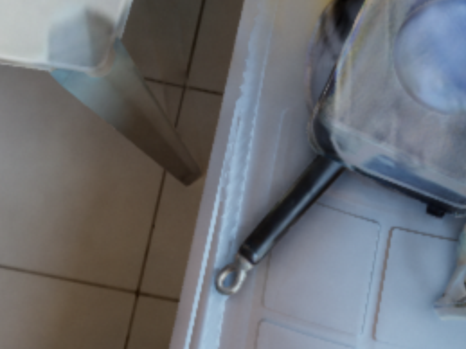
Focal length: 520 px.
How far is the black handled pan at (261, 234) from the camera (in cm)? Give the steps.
True span: about 18.4 cm
Edges: (216, 290), (333, 160)
Span in pixels = sqrt((333 - 216)^2 + (290 - 160)^2) = 175 px
Distance = focal length * true span / span in pixels = 520 * 18.4 / 175 = 54.7 cm
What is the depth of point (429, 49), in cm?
45.9
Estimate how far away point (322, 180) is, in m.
0.552
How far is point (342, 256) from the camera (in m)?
0.575
